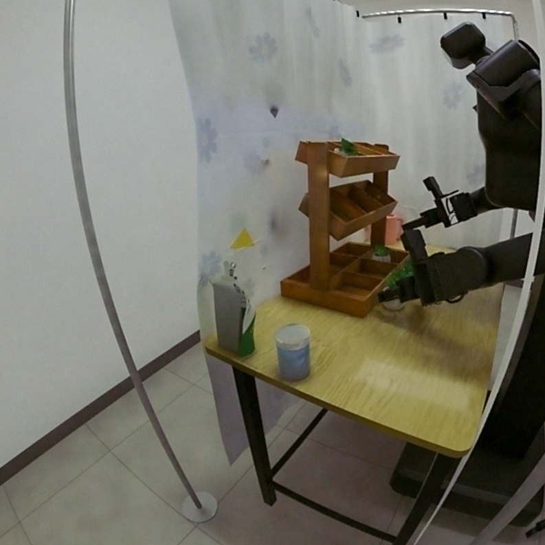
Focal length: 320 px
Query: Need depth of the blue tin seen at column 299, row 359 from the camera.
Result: 55.6 cm.
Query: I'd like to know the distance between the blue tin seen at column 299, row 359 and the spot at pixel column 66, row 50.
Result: 75.3 cm.
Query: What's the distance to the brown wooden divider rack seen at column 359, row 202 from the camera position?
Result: 96.0 cm.
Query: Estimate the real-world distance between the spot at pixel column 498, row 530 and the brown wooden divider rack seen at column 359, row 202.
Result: 90.1 cm.
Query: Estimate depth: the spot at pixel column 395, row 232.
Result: 129.2 cm.
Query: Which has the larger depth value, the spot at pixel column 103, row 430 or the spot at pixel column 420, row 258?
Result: The spot at pixel column 103, row 430.
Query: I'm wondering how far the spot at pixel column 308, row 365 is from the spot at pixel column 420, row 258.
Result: 32.7 cm.
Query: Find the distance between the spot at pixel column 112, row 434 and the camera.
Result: 132.2 cm.
